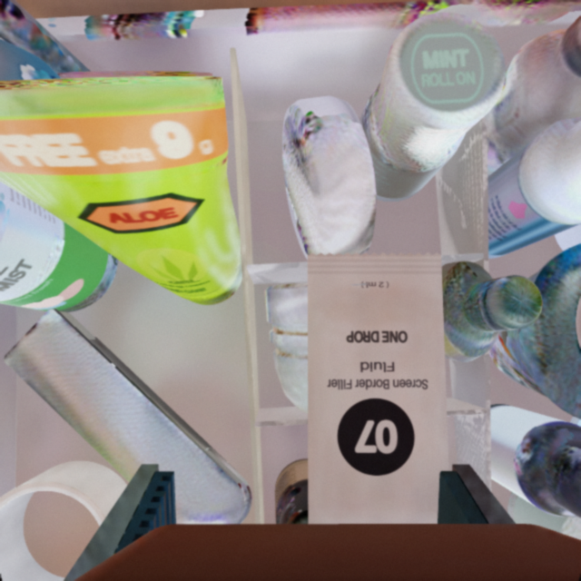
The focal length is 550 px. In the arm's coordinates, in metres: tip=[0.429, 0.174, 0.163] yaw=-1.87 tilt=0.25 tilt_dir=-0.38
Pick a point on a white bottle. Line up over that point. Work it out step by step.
White bottle: pixel (449, 53)
Spot straight below the gripper: (293, 430)
Offset right in the image ≈ 0.039 m
Offset up in the image ≈ 0.110 m
Image right, in the arm's axes = (cos(yaw), sin(yaw)) = (cos(-1.87), sin(-1.87)) = (-0.295, -0.956)
Image up, in the arm's axes = (-sin(yaw), cos(yaw)) = (0.956, -0.295)
Move = offset right × image right + offset up × image up = 0.039 × (-0.295, -0.956) + 0.110 × (0.956, -0.295) = (0.094, -0.070) m
New position = tip + move = (0.429, 0.174) + (0.094, -0.070) = (0.523, 0.104) m
Distance to move = √(0.094² + (-0.070)²) = 0.117 m
Lined up before the move (within 0.02 m)? 0.117 ≥ 0.02, so no
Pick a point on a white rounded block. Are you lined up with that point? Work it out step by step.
White rounded block: pixel (316, 148)
Spot straight below the gripper: (293, 430)
Offset right in the image ≈ 0.005 m
Offset up in the image ≈ 0.092 m
Image right, in the arm's axes = (cos(yaw), sin(yaw)) = (cos(-1.87), sin(-1.87)) = (-0.295, -0.956)
Image up, in the arm's axes = (-sin(yaw), cos(yaw)) = (0.956, -0.295)
Move = offset right × image right + offset up × image up = 0.005 × (-0.295, -0.956) + 0.092 × (0.956, -0.295) = (0.086, -0.032) m
New position = tip + move = (0.429, 0.174) + (0.086, -0.032) = (0.515, 0.142) m
Distance to move = √(0.086² + (-0.032)²) = 0.092 m
Lined up (within 0.02 m)? 0.092 ≥ 0.02, so no
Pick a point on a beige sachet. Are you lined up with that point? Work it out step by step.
Beige sachet: pixel (393, 329)
Spot straight below the gripper: (293, 430)
Offset right in the image ≈ 0.027 m
Offset up in the image ≈ 0.038 m
Image right, in the arm's axes = (cos(yaw), sin(yaw)) = (cos(-1.87), sin(-1.87)) = (-0.295, -0.956)
Image up, in the arm's axes = (-sin(yaw), cos(yaw)) = (0.956, -0.295)
Move = offset right × image right + offset up × image up = 0.027 × (-0.295, -0.956) + 0.038 × (0.956, -0.295) = (0.028, -0.037) m
New position = tip + move = (0.429, 0.174) + (0.028, -0.037) = (0.457, 0.137) m
Distance to move = √(0.028² + (-0.037)²) = 0.046 m
Lined up (within 0.02 m)? 0.046 ≥ 0.02, so no
